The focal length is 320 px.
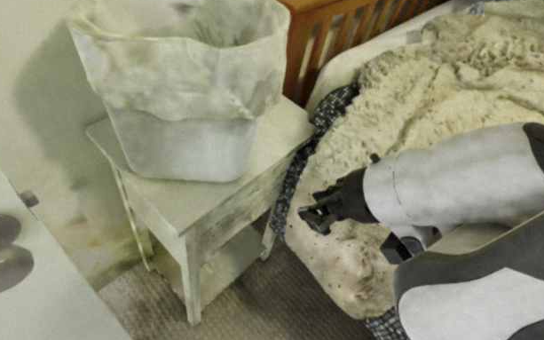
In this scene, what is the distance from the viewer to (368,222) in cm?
42.5

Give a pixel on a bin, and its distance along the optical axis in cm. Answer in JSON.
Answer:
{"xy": [153, 64], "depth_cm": 36.4}

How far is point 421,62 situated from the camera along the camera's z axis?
747 mm

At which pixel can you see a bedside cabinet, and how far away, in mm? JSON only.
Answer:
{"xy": [191, 216], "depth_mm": 528}

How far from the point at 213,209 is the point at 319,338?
0.768 meters

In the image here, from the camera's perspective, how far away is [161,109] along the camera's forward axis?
1.347 ft

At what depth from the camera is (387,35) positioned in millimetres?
902

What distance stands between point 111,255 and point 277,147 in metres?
0.694

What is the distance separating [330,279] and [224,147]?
1.459ft

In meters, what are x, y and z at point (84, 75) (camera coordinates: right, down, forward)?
(-0.339, -0.170, 0.562)

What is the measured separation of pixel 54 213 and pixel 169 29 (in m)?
0.521

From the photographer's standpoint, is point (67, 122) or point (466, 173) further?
point (67, 122)

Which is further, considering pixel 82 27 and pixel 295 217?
pixel 295 217

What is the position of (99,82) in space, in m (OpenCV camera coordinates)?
(-0.214, -0.109, 0.387)

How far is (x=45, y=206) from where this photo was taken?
0.690 meters

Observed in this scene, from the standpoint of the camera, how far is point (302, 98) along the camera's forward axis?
3.063 feet

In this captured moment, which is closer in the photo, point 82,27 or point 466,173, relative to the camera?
point 466,173

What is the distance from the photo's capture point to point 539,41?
0.738m

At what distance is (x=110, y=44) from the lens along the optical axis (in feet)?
1.121
